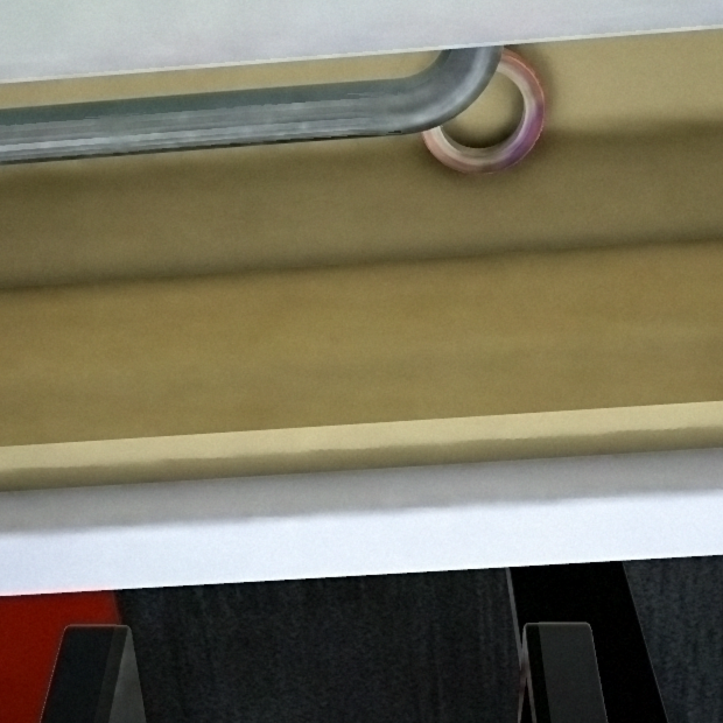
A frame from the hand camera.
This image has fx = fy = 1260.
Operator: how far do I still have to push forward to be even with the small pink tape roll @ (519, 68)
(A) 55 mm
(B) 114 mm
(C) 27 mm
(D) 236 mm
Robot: D
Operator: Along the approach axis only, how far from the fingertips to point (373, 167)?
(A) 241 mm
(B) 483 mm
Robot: A
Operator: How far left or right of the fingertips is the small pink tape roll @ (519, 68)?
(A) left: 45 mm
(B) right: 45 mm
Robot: B
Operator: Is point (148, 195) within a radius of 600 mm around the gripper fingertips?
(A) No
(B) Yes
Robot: B
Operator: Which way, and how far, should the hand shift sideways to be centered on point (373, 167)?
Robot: right: 4 mm
